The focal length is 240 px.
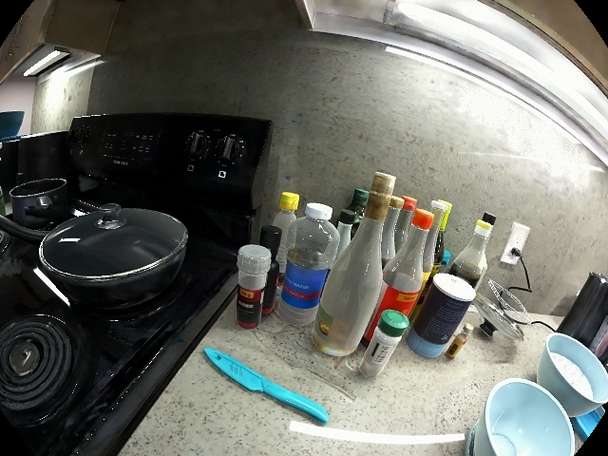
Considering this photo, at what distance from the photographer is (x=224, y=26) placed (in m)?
0.446

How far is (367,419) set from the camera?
0.245m

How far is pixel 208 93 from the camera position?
50.9cm

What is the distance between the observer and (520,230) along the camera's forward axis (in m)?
0.471

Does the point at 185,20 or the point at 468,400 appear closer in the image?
the point at 468,400

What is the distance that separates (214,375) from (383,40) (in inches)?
27.61

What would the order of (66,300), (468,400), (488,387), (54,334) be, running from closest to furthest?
(54,334)
(66,300)
(468,400)
(488,387)

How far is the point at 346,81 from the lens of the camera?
18.00 inches

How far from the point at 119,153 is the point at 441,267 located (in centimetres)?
81.5

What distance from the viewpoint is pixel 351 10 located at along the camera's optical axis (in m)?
0.376

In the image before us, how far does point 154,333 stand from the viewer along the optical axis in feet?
0.833

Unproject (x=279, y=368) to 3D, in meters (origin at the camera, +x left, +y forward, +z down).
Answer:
(0.035, 0.315, 0.205)

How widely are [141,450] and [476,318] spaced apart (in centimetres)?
72.4

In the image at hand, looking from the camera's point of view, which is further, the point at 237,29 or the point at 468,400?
the point at 237,29

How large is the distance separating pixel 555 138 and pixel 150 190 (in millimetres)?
1084

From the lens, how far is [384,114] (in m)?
0.467

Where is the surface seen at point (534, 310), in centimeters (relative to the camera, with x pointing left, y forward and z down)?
(-78.3, 52.9, 27.9)
